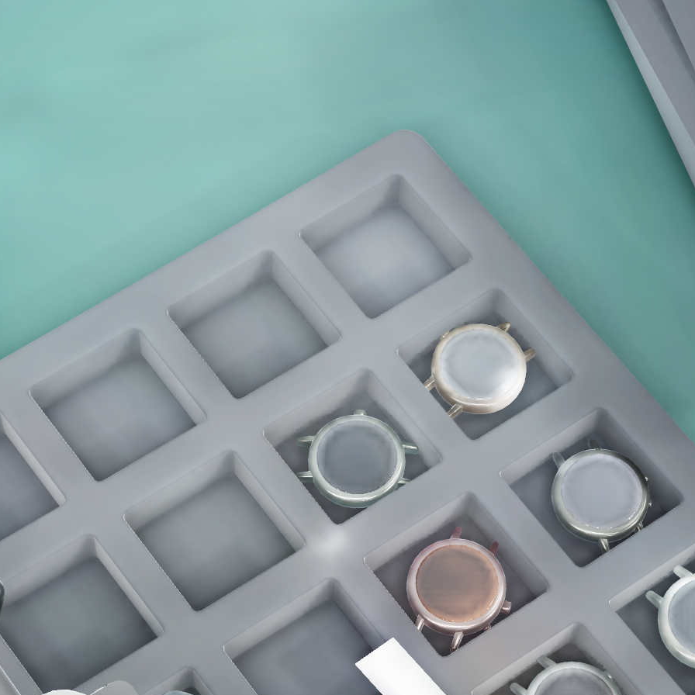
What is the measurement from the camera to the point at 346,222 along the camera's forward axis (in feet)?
3.397

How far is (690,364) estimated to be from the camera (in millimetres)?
1027

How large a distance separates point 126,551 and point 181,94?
24.4cm

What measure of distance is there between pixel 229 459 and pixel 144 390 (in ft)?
0.184

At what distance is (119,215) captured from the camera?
105.6 centimetres

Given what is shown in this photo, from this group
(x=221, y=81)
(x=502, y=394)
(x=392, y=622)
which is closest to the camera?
(x=392, y=622)

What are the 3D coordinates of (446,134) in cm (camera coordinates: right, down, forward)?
(4.6, -9.8, 107.8)

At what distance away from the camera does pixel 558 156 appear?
1.073 metres

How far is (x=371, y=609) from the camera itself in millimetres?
936

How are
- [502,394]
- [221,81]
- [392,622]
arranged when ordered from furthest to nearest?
[221,81] → [502,394] → [392,622]

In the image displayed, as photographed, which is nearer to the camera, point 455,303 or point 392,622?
point 392,622

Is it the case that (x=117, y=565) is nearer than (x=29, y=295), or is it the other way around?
(x=117, y=565)

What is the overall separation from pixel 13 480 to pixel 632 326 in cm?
27.9

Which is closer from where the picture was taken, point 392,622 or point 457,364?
point 392,622

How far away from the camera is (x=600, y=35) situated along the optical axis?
1104 mm

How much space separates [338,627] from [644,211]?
0.247 m

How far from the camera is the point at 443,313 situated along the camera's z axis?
996 millimetres

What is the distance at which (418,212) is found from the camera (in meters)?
1.033

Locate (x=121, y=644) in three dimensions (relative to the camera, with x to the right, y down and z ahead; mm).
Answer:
(-92, 121, 954)

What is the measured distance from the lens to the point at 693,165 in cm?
105.8

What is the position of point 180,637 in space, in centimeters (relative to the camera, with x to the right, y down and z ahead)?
(-6.6, 11.5, 92.9)

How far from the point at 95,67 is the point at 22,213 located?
0.084 m

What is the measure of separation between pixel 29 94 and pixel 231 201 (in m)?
0.110
